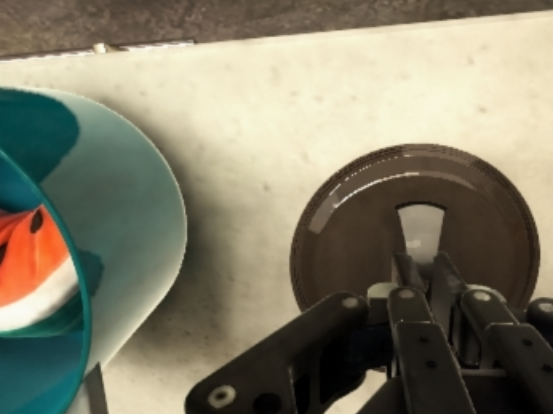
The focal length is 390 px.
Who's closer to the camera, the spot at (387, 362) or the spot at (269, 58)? spot at (387, 362)
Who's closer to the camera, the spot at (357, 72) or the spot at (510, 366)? spot at (510, 366)
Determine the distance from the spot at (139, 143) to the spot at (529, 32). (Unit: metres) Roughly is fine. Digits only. 0.16
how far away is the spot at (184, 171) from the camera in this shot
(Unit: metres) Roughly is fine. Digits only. 0.18
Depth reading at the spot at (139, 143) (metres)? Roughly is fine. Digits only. 0.16
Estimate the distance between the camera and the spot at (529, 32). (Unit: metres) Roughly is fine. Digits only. 0.14
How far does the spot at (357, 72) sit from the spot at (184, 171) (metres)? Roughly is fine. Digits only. 0.09
